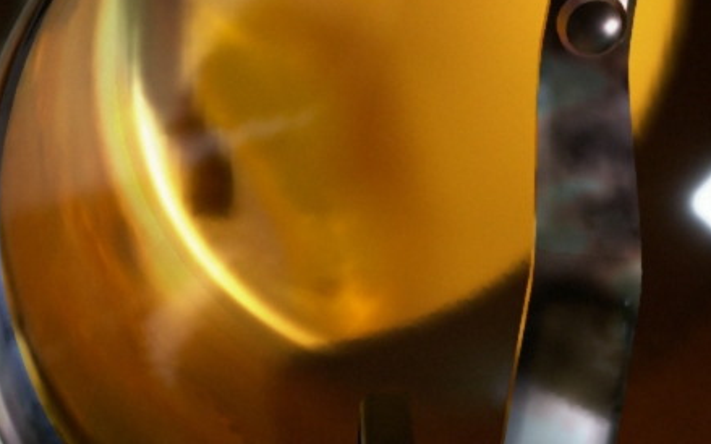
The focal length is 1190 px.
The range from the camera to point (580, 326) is 16.2 centimeters.
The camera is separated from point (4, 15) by 19.0 centimeters.
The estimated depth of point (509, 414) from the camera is 16.8 centimeters.
